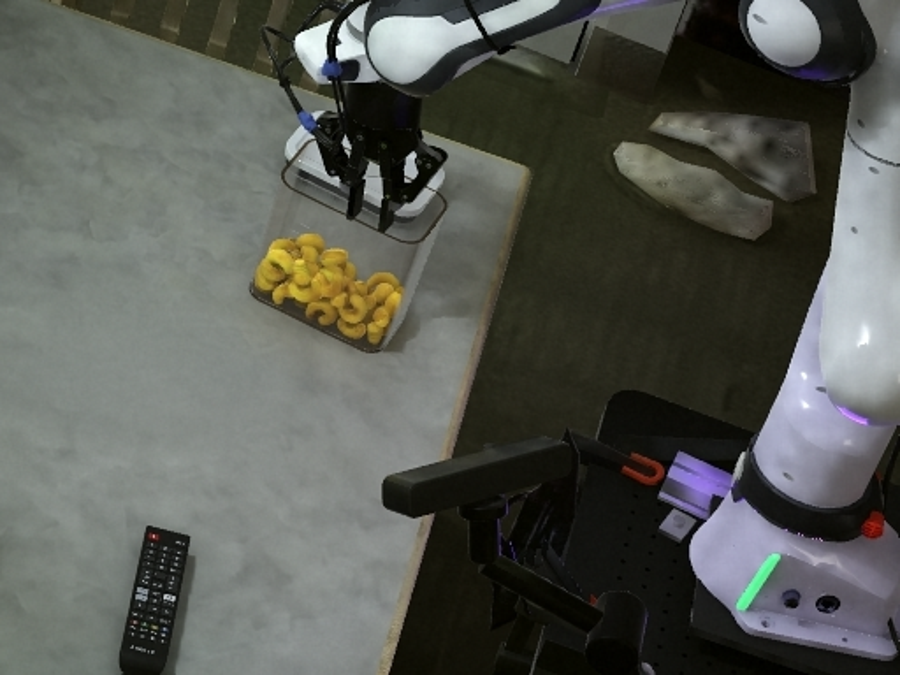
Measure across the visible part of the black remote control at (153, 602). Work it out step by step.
Physical size ≈ 4.2 cm
Opposite edges: (130, 598), (177, 607)
Size in the image = √((177 − 130)² + (607 − 598)²) = 48 px
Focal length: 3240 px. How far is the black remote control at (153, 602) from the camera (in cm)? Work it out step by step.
Distance = focal length × physical size ÷ size in the image = 3240 × 4.2 ÷ 48 = 283.5 cm
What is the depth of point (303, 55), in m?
3.026
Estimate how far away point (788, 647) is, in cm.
301.7
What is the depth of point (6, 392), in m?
3.032
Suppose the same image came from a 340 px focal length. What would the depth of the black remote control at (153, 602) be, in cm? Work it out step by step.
Distance = focal length × physical size ÷ size in the image = 340 × 4.2 ÷ 48 = 29.8 cm
